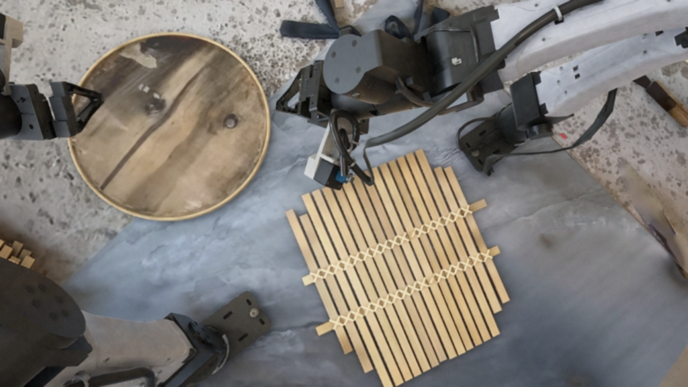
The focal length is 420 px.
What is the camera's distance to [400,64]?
40.0cm

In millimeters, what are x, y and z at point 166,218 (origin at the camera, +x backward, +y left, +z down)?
(-640, 269, 37)

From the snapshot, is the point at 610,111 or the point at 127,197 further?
the point at 127,197

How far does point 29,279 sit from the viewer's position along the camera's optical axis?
282 mm

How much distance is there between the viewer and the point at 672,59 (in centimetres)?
43.7

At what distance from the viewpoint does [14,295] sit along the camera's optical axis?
0.836 ft

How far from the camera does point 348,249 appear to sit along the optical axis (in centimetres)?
67.1

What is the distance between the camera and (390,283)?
671mm

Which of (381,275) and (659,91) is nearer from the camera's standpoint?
(381,275)

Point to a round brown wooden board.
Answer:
[209,119]

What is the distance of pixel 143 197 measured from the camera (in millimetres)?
643

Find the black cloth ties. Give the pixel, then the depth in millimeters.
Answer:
(328, 29), 728 millimeters

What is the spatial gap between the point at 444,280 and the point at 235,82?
468mm

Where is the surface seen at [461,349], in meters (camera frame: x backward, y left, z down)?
(-0.668, -0.187, 0.248)

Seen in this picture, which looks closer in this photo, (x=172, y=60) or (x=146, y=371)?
(x=146, y=371)

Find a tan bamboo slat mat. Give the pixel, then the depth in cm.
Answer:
(357, 344), 65.0 cm

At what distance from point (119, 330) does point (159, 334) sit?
0.070 m

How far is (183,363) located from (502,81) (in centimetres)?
46.0

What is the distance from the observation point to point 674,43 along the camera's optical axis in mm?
413

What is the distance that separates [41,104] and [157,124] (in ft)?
0.613
